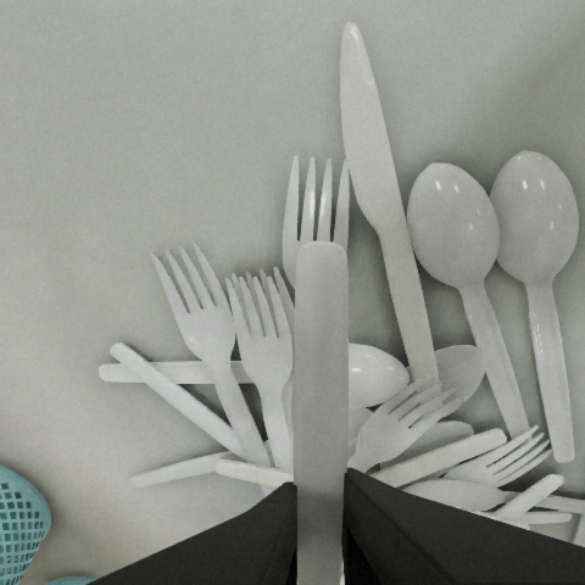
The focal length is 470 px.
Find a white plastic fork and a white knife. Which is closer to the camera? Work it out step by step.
White plastic fork: at (482, 475), depth ≈ 23.5 cm
White knife: at (404, 271), depth ≈ 19.0 cm
Compare the depths: 19.0 < 23.5
Closer: white knife
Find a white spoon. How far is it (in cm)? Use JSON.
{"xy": [546, 230], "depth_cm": 17.7}
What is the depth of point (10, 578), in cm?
25.4
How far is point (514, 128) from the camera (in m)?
0.169
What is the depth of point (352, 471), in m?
0.101
